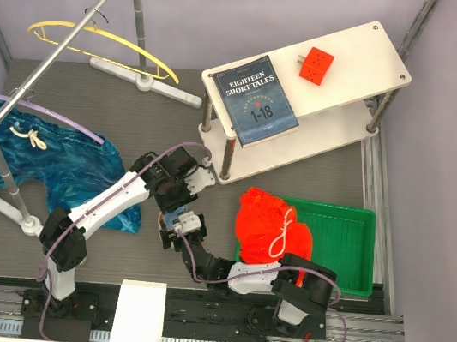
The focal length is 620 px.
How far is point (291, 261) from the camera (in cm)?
130.7
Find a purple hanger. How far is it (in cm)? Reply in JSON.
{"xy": [41, 109], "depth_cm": 139.0}
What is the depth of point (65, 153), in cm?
154.6
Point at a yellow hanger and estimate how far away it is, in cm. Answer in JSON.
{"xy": [138, 49], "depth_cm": 148.0}
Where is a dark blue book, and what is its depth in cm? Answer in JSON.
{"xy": [253, 119], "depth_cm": 150.8}
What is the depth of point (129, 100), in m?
1.95
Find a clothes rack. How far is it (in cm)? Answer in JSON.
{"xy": [28, 223], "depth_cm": 173.3}
